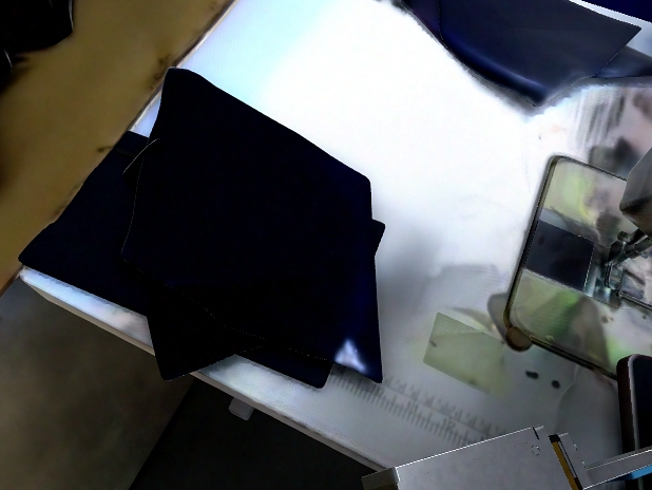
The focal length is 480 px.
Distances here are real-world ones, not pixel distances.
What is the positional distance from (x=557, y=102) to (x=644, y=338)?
0.228 meters

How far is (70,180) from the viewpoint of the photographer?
1.239 feet

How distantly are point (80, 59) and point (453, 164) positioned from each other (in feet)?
1.136

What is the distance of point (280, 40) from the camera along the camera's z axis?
0.472m

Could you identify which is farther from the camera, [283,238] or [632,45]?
[632,45]

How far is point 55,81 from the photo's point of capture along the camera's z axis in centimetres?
41.6

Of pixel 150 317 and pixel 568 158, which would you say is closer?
pixel 150 317

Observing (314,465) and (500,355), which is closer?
(500,355)

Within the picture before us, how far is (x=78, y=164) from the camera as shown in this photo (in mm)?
384

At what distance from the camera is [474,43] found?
1.537 feet

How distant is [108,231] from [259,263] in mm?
120

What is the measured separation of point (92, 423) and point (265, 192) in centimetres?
49.0

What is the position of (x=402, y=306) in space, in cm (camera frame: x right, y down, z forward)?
(5.6, 4.5, 35.1)

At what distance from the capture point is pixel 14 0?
0.424 m

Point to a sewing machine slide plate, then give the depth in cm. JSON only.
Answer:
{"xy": [566, 261], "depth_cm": 37.4}

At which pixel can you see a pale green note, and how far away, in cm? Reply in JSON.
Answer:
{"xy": [467, 365], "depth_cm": 33.4}

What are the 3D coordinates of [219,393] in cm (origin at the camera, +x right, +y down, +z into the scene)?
(-22.4, 31.3, 100.8)

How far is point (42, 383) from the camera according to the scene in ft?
1.669

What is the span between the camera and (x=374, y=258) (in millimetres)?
351
